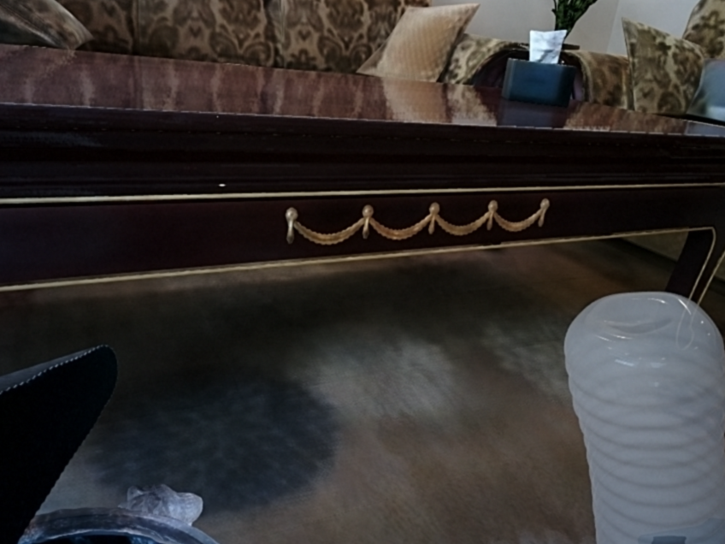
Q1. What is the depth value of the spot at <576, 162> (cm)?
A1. 94.6 centimeters

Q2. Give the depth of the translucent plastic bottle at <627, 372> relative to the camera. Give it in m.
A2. 0.191 meters

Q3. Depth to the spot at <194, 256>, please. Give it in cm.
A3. 70.7 centimeters

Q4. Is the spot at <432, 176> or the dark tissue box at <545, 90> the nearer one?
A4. the spot at <432, 176>

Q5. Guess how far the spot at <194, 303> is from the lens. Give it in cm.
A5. 132.9 centimeters

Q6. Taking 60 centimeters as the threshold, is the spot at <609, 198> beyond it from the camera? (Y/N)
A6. Y

